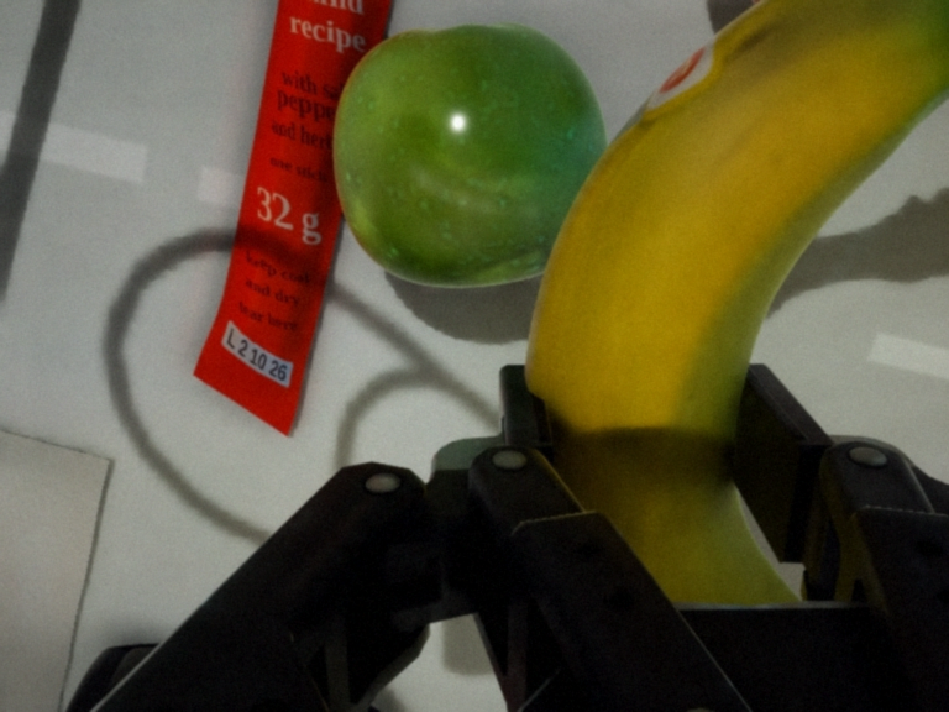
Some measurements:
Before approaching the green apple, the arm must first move 29 mm left and 56 mm up.
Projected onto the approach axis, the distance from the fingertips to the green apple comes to 41 mm.
